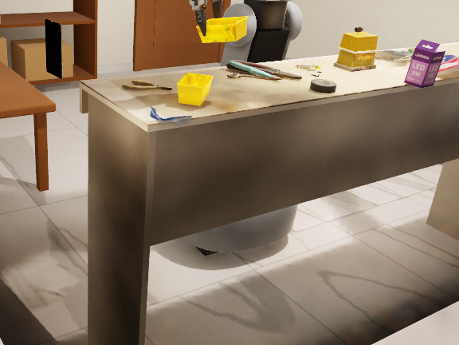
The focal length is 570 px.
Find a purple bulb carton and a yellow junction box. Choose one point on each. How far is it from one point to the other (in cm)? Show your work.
Purple bulb carton: at (418, 69), depth ~ 156.0 cm
Yellow junction box: at (216, 34), depth ~ 131.7 cm
Offset in the image plane ~ 57.9 cm
Depth offset = 156.0 - 131.7 = 24.3 cm
Total distance = sqrt(offset in the image plane**2 + depth offset**2) = sqrt(57.9**2 + 24.3**2) = 62.8 cm
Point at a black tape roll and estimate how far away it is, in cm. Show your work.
Pixel: (327, 89)
Opposite edges: (310, 83), (336, 88)
Span in pixels = sqrt((336 - 310)**2 + (88 - 83)**2) = 26 px
True span ~ 6.7 cm
Depth = focal length * true span / span in pixels = 570 * 6.7 / 26 = 146.9 cm
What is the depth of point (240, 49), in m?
1.988
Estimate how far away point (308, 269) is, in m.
2.229
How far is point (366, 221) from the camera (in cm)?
261.2
